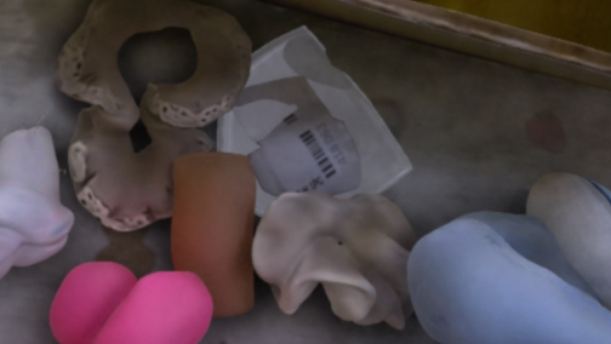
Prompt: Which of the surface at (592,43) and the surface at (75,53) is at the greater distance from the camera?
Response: surface at (592,43)

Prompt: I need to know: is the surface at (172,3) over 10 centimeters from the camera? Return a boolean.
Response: true

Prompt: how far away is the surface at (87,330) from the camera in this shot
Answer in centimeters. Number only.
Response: 16.1

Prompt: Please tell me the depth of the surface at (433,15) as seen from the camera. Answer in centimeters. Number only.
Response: 13.2

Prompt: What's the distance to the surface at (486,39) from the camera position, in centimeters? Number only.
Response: 13.5

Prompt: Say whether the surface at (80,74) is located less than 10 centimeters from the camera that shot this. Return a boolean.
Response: false

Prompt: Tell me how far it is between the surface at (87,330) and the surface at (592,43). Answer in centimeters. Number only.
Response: 21.8

